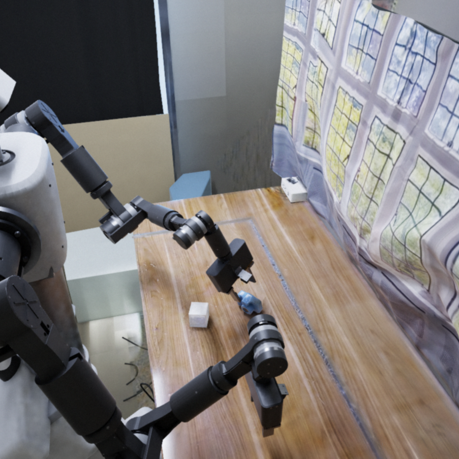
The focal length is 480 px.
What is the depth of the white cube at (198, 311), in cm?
140.2
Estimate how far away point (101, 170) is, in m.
1.464
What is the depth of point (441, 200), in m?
1.099
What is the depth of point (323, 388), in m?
1.248
